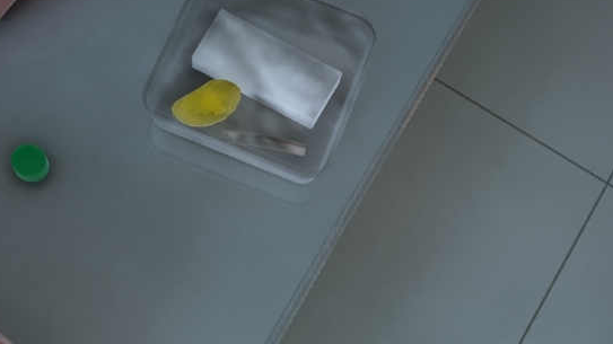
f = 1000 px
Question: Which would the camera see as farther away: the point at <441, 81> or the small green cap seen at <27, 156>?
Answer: the point at <441, 81>

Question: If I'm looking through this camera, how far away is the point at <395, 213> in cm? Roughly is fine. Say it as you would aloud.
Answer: one hundred eight centimetres

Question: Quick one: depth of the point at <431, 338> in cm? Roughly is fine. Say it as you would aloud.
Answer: one hundred four centimetres

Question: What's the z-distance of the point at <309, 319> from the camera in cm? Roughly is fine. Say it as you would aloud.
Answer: one hundred three centimetres

